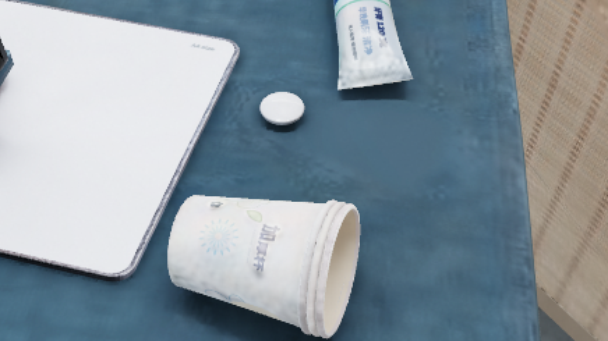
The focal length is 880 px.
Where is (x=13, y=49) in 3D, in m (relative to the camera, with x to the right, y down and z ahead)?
(-0.210, -0.087, 0.630)

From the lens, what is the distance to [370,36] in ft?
2.013

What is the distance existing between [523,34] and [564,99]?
0.097 metres

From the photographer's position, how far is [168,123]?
1.908 feet

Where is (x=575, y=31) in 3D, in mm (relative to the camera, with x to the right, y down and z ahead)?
(319, -164, 1047)

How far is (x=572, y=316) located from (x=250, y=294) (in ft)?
3.057

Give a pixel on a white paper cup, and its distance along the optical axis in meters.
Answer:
[237, 270], 0.451 meters

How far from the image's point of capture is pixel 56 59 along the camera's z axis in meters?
0.623

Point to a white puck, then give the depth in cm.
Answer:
[280,102], 58.9 cm

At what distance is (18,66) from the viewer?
618 mm

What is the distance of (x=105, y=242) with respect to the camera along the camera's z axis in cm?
51.4

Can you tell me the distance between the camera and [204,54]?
628mm

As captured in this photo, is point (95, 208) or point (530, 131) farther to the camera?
point (530, 131)

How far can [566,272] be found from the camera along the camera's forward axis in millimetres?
1245

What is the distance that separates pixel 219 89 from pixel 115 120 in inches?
2.93

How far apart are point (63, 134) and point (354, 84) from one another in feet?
0.648

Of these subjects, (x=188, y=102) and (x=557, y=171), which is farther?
(x=557, y=171)

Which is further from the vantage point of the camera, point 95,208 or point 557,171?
point 557,171

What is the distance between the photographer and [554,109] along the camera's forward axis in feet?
3.707
